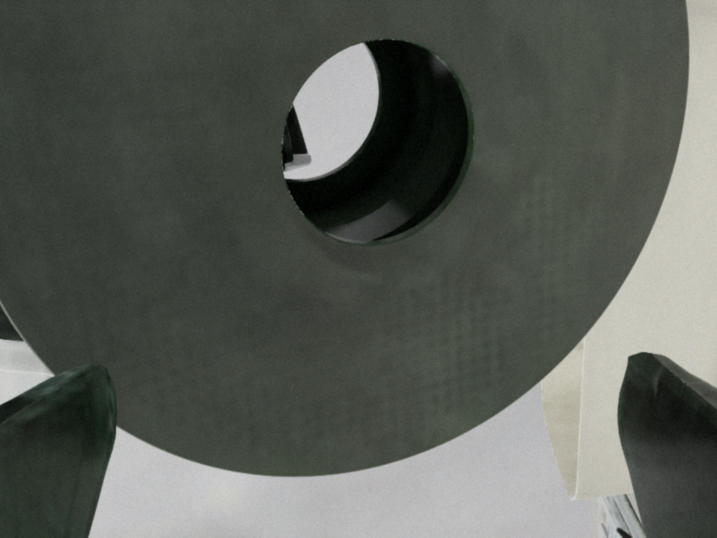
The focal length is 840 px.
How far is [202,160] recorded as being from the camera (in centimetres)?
20.3

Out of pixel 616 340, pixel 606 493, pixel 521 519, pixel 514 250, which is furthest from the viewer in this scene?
pixel 521 519

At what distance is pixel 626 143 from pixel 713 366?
0.845ft

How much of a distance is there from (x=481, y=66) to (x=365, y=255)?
2.32 inches

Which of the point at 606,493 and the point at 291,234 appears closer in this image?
the point at 291,234

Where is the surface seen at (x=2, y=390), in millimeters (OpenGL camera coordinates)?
(-177, -60, -424)

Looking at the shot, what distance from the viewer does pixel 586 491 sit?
51.1cm

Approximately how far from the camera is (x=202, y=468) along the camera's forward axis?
2.804 feet

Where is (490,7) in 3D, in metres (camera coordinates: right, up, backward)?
(0.034, 0.067, -0.217)

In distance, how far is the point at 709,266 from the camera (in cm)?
42.3

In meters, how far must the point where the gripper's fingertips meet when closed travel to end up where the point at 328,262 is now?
0.09

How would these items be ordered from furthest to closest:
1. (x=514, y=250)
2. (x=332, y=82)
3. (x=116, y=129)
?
(x=332, y=82) → (x=514, y=250) → (x=116, y=129)

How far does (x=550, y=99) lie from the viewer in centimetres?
23.3

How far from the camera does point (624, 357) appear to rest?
454 mm

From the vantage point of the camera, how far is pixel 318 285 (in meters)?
0.23

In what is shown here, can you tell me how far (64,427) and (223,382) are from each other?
98 mm

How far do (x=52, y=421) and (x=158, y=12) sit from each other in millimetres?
101

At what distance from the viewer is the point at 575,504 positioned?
0.88m

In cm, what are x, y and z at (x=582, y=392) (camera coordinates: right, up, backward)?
(12.5, -6.9, -46.7)

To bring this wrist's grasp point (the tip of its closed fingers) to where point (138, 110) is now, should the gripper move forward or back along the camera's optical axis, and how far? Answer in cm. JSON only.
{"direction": "forward", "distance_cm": 5.2}

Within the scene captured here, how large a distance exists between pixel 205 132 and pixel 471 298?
9.4cm

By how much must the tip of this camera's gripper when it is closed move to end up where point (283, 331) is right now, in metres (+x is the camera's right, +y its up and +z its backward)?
(-0.021, -0.003, -0.087)

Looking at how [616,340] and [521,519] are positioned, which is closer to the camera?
[616,340]

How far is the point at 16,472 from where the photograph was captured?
0.372ft

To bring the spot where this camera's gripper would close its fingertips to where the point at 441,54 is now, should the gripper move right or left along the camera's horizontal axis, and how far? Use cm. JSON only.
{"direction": "right", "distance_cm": 2.0}

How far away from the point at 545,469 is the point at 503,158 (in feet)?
2.25
